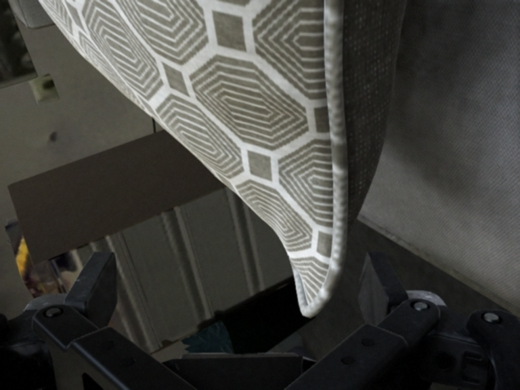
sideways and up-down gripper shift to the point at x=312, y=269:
3.0 cm right, then 1.9 cm down.
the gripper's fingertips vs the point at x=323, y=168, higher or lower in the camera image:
Lower.
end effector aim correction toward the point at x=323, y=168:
3.2 cm right, then 3.4 cm up.
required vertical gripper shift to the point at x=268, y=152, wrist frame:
3.9 cm up.
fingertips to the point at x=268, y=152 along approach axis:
2.1 cm.
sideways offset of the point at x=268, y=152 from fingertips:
1.0 cm right.
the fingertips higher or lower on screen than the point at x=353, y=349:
Higher.
